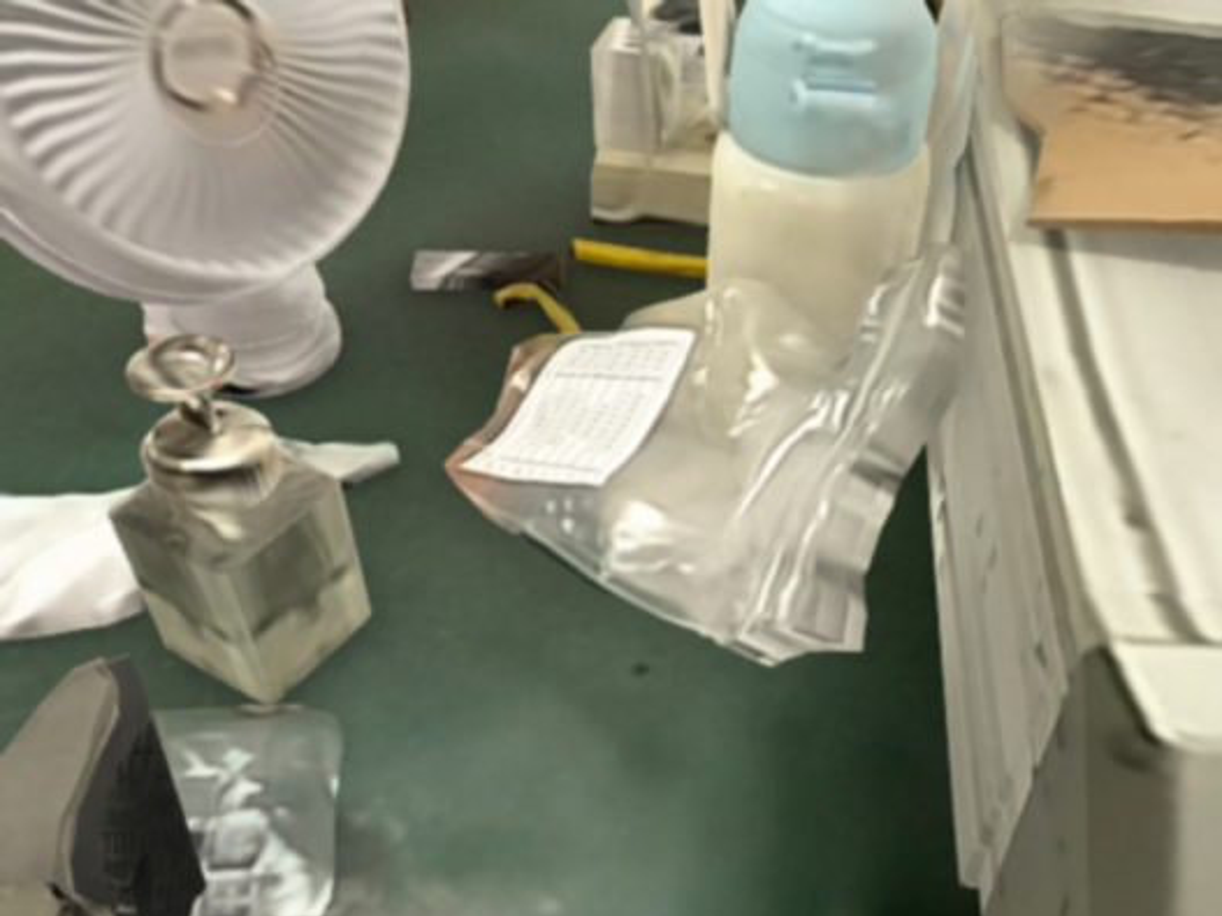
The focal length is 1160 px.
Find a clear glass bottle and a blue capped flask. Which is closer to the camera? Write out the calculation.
Clear glass bottle: pixel (293, 594), depth ≈ 35.2 cm
Blue capped flask: pixel (845, 258), depth ≈ 40.9 cm
Compare the depths: 35.2 < 40.9
Closer to the camera: clear glass bottle
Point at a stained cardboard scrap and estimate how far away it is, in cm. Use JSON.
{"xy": [1174, 84], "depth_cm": 38.6}
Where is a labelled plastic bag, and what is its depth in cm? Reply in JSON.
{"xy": [594, 446], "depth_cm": 40.1}
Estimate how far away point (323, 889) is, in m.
0.326
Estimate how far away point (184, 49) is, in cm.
37.2
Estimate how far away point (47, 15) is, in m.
0.346
